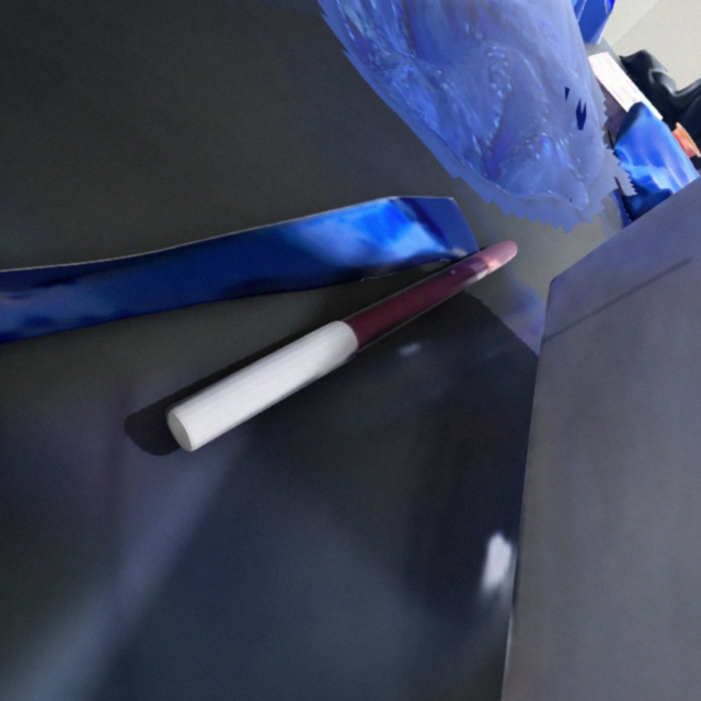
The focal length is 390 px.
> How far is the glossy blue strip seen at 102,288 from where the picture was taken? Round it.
8 cm
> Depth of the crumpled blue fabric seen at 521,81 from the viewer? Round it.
17 cm
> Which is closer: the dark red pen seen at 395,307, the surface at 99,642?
The surface at 99,642
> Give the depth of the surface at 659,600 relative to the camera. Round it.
6 cm
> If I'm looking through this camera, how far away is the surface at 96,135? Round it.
10 cm
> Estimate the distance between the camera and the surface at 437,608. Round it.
10 cm
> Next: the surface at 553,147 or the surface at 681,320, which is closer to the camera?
The surface at 681,320
